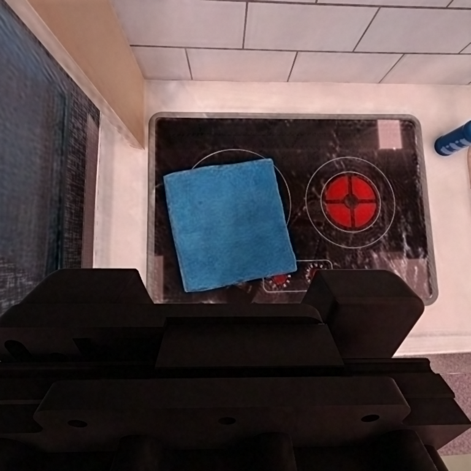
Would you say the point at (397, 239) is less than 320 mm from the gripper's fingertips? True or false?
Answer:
true
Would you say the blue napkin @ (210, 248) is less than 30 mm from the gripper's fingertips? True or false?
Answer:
false
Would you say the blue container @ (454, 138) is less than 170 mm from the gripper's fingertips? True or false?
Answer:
false
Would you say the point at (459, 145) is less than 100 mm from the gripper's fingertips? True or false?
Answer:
false
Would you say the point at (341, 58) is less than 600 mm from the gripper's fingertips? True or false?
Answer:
true
